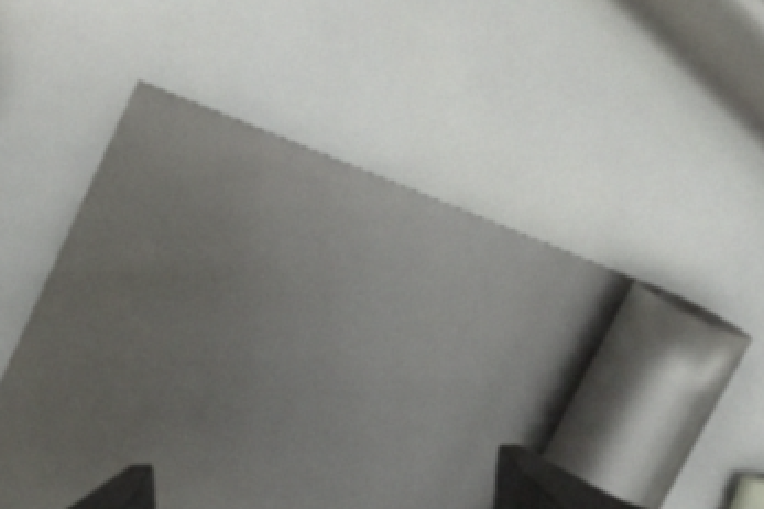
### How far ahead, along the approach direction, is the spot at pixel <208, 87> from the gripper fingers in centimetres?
Looks like 11.0 centimetres.

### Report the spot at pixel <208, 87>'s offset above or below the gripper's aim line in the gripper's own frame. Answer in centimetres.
Move the gripper 2.0 centimetres up.

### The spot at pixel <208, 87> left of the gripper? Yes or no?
yes

